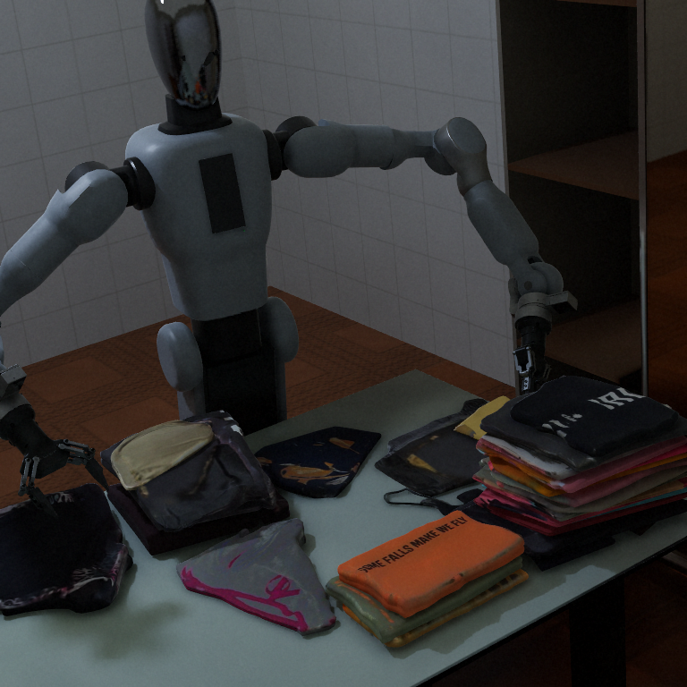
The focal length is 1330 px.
- I'd like the distance from the camera to the gray folded garment near [273, 567]. (in metres) Roughly is fine. Leave out the unit.
= 2.2
- How far is the navy floral garment near [311, 453] from where the picture was taken? (in metres) Roughly is fine. Leave out the unit.
= 2.6
- How far from the folded charcoal garment near [215, 474] is the beige cloth near [177, 444]? (in metres) Roughly is fine. Leave out the unit.
= 0.1
- Is distance camera to the folded charcoal garment near [215, 474] smaller than 1 m? True or false?
= False
- Is the beige cloth near [177, 444] nearer the camera than pixel [462, 594], or is it the reverse?
= pixel [462, 594]
- Pixel [110, 480] vs pixel [305, 479], which is nearer the lens?
= pixel [305, 479]
- Pixel [500, 241] and pixel [597, 435]: which one is nearer to the camera?
= pixel [597, 435]
